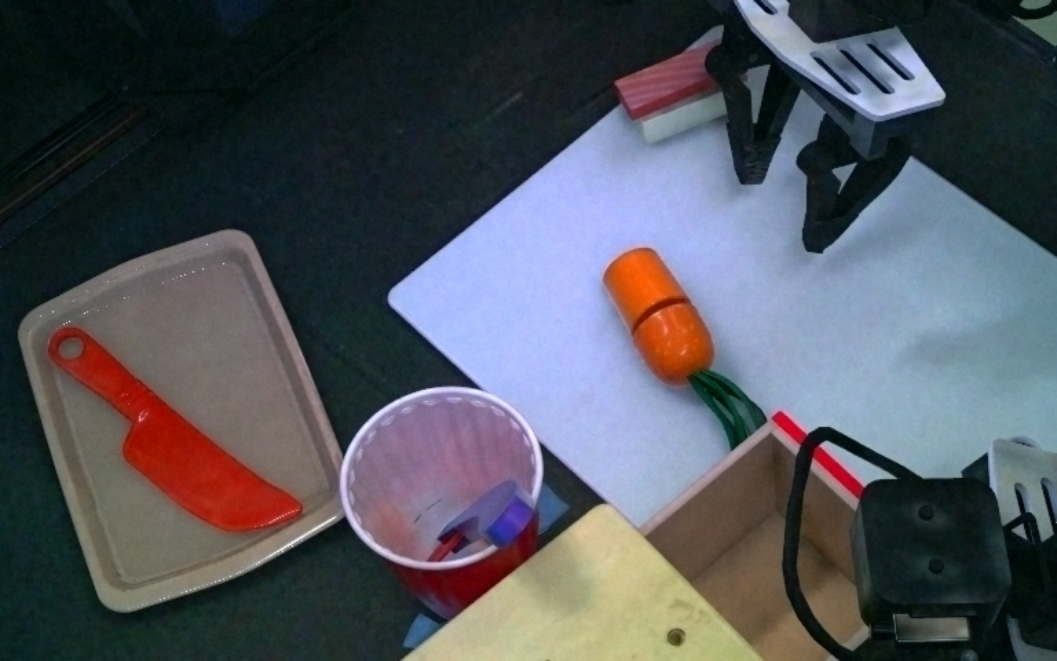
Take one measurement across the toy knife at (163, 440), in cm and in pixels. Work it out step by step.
Actual span ≈ 3.9 cm
Edges: (139, 471), (182, 417)
Span in pixels = √((182 − 139)² + (471 − 417)²) = 69 px
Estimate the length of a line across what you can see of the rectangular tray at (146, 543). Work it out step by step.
Actual span ≈ 15.3 cm
Edges: (53, 463), (310, 375)
Span in pixels = √((310 − 53)² + (463 − 375)²) = 272 px
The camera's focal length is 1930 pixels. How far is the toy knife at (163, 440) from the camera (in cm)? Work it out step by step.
Depth = focal length × actual span / span in pixels = 1930 × 3.9 / 69 = 109.1 cm
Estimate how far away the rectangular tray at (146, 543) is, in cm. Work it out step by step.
Depth = focal length × actual span / span in pixels = 1930 × 15.3 / 272 = 108.6 cm
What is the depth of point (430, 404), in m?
0.965
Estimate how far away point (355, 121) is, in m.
1.206
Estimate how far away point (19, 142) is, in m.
1.239
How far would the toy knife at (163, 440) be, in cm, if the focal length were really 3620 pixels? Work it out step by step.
Depth = focal length × actual span / span in pixels = 3620 × 3.9 / 69 = 204.6 cm
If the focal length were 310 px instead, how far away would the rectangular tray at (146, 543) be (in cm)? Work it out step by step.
Depth = focal length × actual span / span in pixels = 310 × 15.3 / 272 = 17.4 cm
